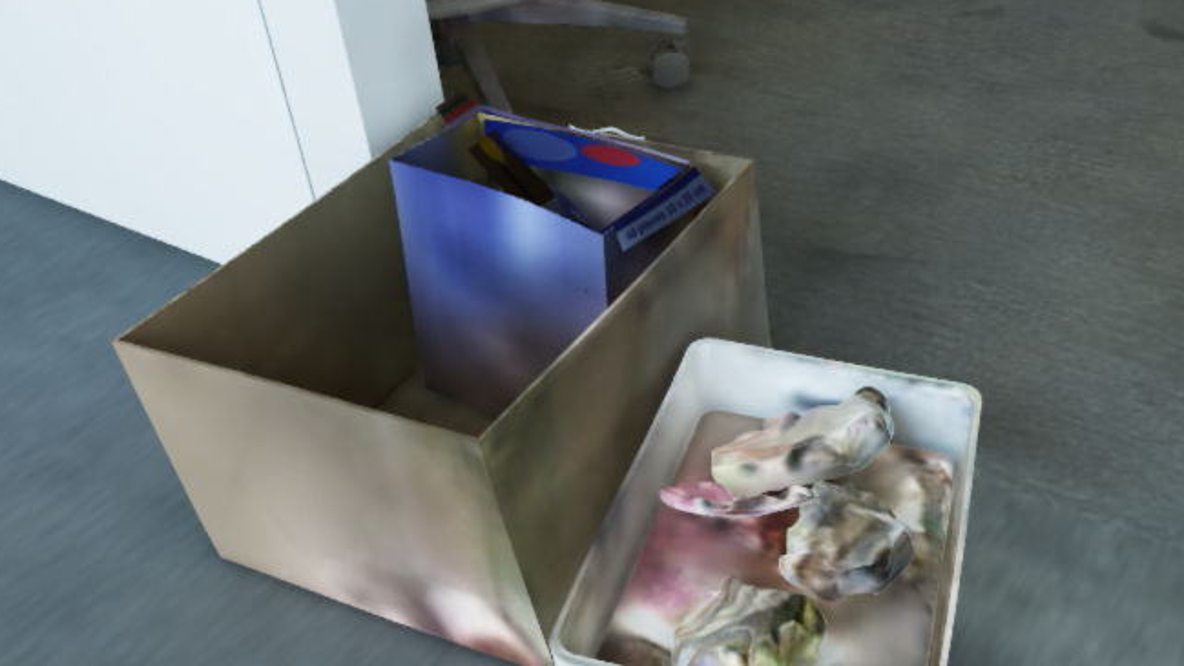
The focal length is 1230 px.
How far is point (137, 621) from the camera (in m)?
1.111
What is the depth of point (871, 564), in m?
0.924
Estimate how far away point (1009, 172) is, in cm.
164.8
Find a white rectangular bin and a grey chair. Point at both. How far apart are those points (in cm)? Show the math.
White rectangular bin: pixel (783, 635), depth ≈ 85.8 cm
Grey chair: pixel (456, 8), depth ≈ 152.6 cm
Difference across the image ≈ 75.4 cm
Depth difference = 152.6 − 85.8 = 66.8 cm
Total distance = √(difference across the image² + depth difference²) = √(75.4² + 66.8²) = 100.7 cm
